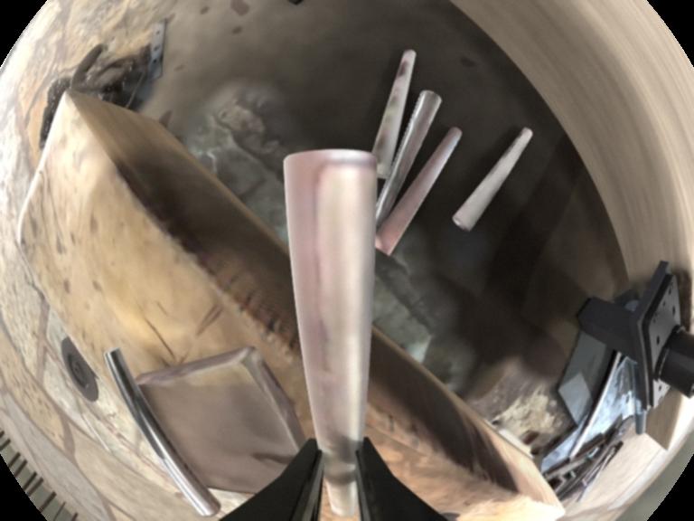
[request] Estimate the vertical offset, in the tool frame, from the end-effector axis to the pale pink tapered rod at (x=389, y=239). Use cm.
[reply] Up 7.8cm
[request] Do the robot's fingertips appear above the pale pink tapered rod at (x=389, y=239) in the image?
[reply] No
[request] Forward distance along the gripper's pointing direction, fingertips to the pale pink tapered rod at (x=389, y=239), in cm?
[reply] Roughly 18.3cm
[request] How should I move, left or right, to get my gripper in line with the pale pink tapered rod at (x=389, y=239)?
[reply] Right
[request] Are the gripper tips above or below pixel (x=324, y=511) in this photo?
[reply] Above
